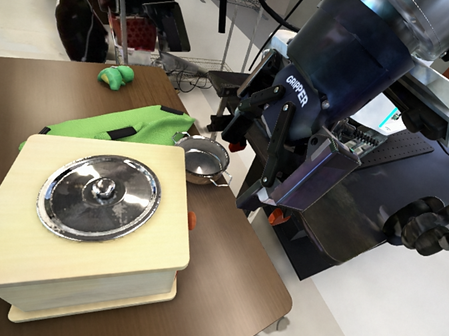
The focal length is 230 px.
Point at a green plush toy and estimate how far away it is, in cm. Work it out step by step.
Pixel: (110, 75)
Endpoints: (106, 82), (130, 67)
Apparent size = sqrt((130 - 106)^2 + (82 - 67)^2) = 28 px
Actual size ≈ 6.2 cm
Distance = focal length * actual size / apparent size = 230 * 6.2 / 28 = 50.9 cm
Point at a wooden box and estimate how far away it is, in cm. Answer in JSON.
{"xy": [147, 255], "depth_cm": 19.0}
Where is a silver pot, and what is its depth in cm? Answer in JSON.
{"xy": [210, 163], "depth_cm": 43.2}
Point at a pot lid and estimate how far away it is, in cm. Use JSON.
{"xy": [104, 199], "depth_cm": 20.5}
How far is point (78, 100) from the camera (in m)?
0.44
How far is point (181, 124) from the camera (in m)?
0.44
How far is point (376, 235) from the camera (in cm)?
42.8
